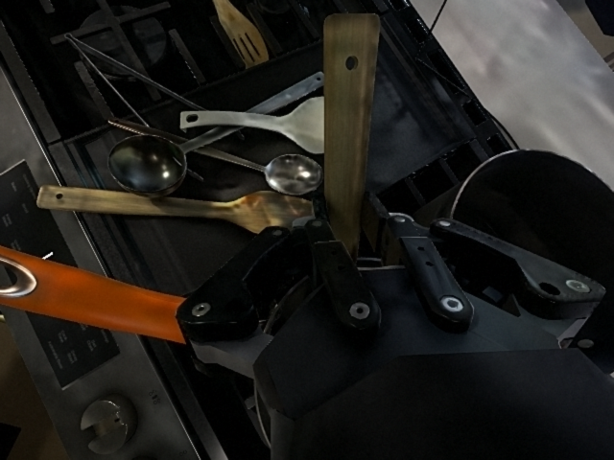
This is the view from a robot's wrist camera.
What's the camera's distance to the small metal utensil at (307, 172)?
a: 727 millimeters
b: 337 millimeters
b
Figure out whether the stovetop grate at (47, 122) or point (304, 371) is nearer the camera.
a: point (304, 371)
b: the stovetop grate at (47, 122)
a
What's the straight distance from the range knob at (113, 413) over to the small metal utensil at (307, 172)?
a: 647 millimeters
b: 2446 millimeters
c: 333 millimeters
d: 1258 millimeters
c
From this vantage point, how far off is the wooden spatula at (251, 205)?
a: 318 millimeters
b: 171 millimeters
a
Which one is less deep in the scene, point (575, 185) or point (376, 25)?
a: point (376, 25)
b: point (575, 185)
a
Depth comparison between point (207, 351) and point (277, 325): which is farther?
a: point (277, 325)
b: point (207, 351)
a
